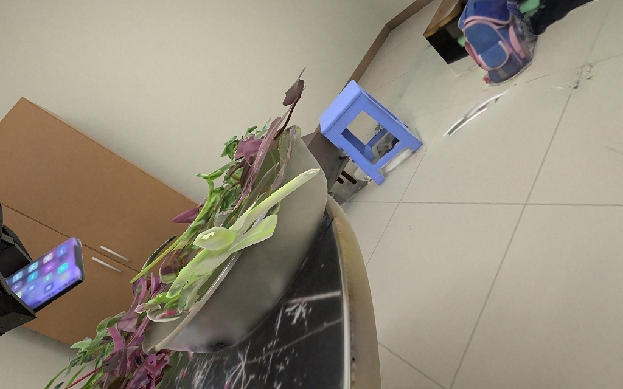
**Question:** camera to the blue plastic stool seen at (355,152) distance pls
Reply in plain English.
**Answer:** In camera coordinates, the blue plastic stool seen at (355,152) has a depth of 1.696 m.

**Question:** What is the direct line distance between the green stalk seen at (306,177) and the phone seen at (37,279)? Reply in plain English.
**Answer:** The distance of the green stalk seen at (306,177) from the phone seen at (37,279) is about 0.341 m.

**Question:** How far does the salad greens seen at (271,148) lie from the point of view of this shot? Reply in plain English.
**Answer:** The image puts the salad greens seen at (271,148) at a depth of 0.251 m.

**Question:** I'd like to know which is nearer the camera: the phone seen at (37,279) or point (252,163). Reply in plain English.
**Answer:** Depth-wise, of the phone seen at (37,279) and point (252,163), the nearer is point (252,163).

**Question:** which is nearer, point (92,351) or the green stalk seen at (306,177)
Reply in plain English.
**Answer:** Comparing point (92,351) and the green stalk seen at (306,177), the smaller distance from the camera belongs to the green stalk seen at (306,177).

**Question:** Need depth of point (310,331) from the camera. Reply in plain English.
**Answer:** From the viewpoint of this photo, point (310,331) is 0.182 m away.

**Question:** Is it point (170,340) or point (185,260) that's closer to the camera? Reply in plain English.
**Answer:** Depth-wise, of point (170,340) and point (185,260), the nearer is point (170,340).

